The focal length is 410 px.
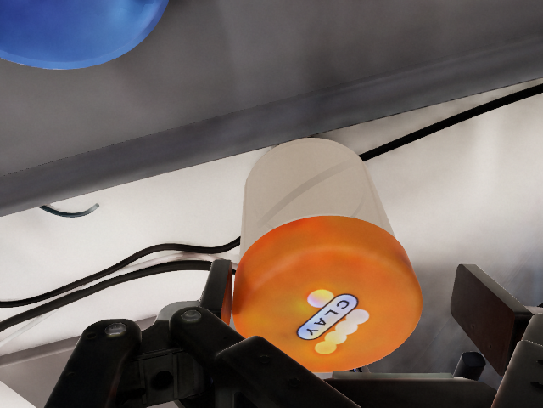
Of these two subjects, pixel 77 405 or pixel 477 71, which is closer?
pixel 77 405

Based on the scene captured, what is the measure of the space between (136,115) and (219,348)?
5.28 inches

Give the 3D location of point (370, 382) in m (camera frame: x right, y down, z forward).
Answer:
(0.022, 0.040, 0.092)

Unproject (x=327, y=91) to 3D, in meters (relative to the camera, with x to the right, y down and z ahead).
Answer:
(0.025, -0.051, 0.188)

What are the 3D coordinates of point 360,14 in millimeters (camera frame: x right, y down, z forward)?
(37, -78, 170)

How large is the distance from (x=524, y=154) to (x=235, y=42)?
15.7 cm

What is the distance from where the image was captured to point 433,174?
0.220m

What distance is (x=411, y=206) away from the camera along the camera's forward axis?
232mm

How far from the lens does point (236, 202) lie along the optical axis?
22.9 centimetres

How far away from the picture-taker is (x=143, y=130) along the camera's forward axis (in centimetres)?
20.0

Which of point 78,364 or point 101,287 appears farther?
point 101,287

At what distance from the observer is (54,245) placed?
9.62 inches

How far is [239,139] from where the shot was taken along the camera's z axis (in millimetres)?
185

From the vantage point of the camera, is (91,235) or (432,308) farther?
(432,308)

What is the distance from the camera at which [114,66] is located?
18.1 cm

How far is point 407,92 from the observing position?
0.177m

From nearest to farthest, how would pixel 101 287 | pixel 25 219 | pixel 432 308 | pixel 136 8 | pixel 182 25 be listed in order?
pixel 136 8, pixel 182 25, pixel 25 219, pixel 101 287, pixel 432 308

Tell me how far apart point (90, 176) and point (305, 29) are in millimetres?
119

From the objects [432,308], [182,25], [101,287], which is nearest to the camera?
[182,25]

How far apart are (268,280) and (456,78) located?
0.382 ft

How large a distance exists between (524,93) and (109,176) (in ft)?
0.645

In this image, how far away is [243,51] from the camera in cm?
17.9

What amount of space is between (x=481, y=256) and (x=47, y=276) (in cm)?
27.1
